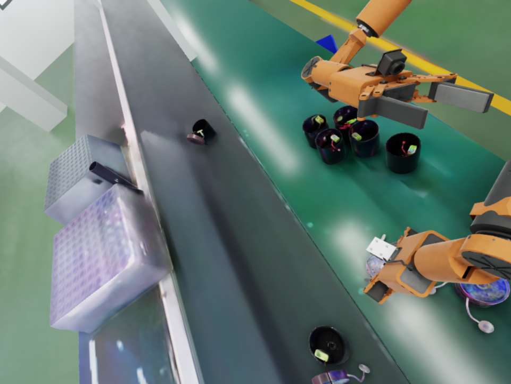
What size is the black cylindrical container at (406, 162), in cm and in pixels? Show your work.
Actual size ≈ 9.0 cm
Opposite edges: (403, 132), (403, 173)
Size in the image = 173 - 132 = 41 px
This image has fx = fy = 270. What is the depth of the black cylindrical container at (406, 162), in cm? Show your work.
Depth = focal length · actual size / size in the image = 270 · 9.0 / 41 = 59.3 cm
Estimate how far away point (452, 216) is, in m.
0.526
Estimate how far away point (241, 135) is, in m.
0.905
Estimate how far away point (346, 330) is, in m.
0.535
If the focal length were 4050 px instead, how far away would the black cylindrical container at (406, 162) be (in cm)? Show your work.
Depth = focal length · actual size / size in the image = 4050 · 9.0 / 41 = 889.0 cm
